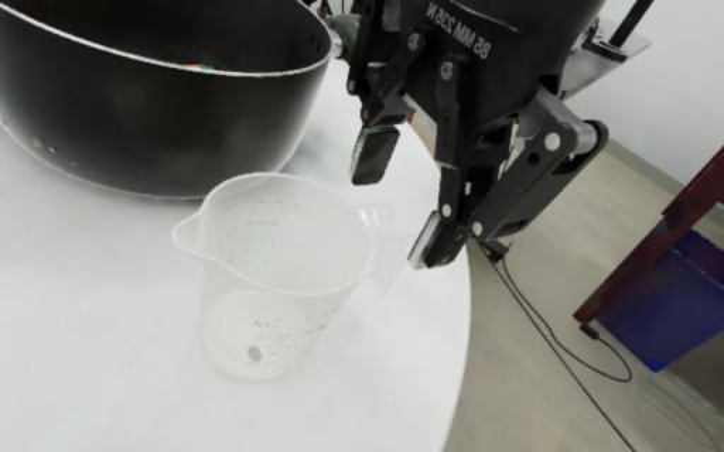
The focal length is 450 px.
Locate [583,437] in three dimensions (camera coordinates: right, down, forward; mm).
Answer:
(599, 572, 1223)

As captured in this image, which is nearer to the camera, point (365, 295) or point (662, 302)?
point (365, 295)

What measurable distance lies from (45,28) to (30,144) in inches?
3.56

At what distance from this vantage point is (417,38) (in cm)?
18.6

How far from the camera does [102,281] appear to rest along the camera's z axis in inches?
10.03

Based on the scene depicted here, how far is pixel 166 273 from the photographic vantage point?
27.3 cm

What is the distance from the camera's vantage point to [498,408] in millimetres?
1196

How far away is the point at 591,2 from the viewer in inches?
5.82

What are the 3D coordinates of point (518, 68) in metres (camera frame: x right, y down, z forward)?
(0.055, -0.055, 0.158)

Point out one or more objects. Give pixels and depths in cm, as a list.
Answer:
- clear measuring cup (246,310): 19.3 cm

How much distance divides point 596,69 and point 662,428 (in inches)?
47.01

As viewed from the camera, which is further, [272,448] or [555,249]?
[555,249]

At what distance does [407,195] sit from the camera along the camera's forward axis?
430mm

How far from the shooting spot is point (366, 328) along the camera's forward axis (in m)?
0.294

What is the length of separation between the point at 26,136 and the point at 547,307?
5.281 feet

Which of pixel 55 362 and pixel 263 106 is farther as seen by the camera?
pixel 263 106

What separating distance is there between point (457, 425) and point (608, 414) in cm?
52.5

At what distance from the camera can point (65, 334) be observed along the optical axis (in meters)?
0.226
